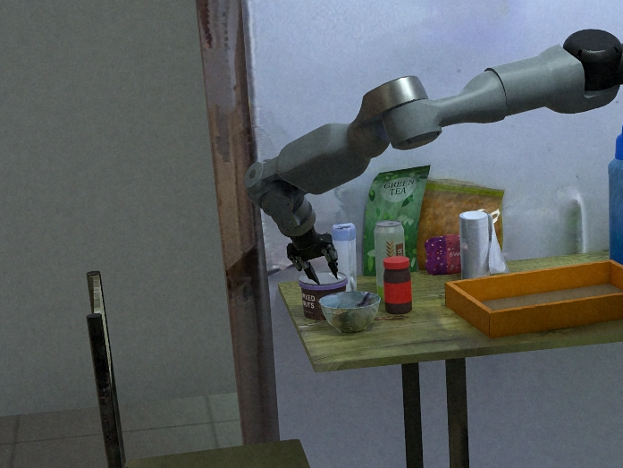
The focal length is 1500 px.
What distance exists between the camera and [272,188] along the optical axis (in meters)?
2.728

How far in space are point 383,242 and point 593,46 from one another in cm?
77.9

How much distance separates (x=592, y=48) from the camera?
2566 millimetres

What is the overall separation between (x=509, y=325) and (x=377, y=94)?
0.656 meters

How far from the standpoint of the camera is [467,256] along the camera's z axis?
10.724ft

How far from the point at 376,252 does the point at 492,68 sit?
0.755 meters

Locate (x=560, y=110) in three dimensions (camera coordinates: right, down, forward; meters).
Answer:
(0.428, -0.212, 2.599)

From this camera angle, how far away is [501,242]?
341.6cm

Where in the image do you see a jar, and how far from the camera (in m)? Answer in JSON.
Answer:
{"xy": [394, 303], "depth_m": 3.114}

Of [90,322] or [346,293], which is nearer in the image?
[90,322]

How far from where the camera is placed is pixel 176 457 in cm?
325.0

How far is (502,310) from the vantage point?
293.0 centimetres

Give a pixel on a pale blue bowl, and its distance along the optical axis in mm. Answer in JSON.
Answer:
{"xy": [344, 309], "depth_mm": 2974}

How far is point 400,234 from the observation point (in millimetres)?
3197

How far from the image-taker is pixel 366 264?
3415 millimetres

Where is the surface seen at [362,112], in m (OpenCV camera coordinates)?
(0.086, -0.205, 2.537)

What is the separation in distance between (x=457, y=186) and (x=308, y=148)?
0.849m

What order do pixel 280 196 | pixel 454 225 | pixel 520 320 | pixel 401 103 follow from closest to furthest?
pixel 401 103 → pixel 280 196 → pixel 520 320 → pixel 454 225

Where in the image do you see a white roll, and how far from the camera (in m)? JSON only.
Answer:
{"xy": [474, 240], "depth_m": 3.251}

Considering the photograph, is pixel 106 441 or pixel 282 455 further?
pixel 282 455
